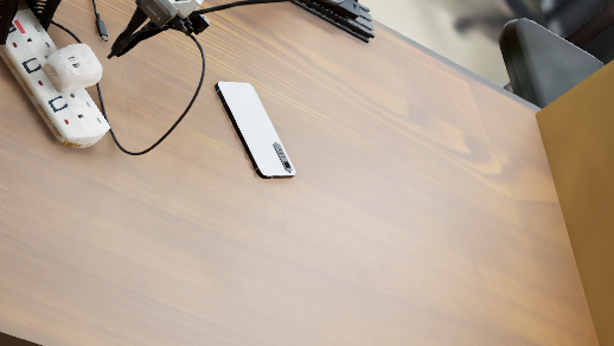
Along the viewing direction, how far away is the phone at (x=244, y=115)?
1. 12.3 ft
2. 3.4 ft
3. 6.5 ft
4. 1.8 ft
3
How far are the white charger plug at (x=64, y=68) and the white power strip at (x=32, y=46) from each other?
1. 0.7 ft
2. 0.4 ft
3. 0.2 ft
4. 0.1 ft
3
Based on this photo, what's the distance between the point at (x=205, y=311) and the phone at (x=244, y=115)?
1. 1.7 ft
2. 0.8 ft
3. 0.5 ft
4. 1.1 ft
4
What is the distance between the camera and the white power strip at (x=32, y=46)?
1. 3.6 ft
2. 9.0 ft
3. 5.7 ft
3
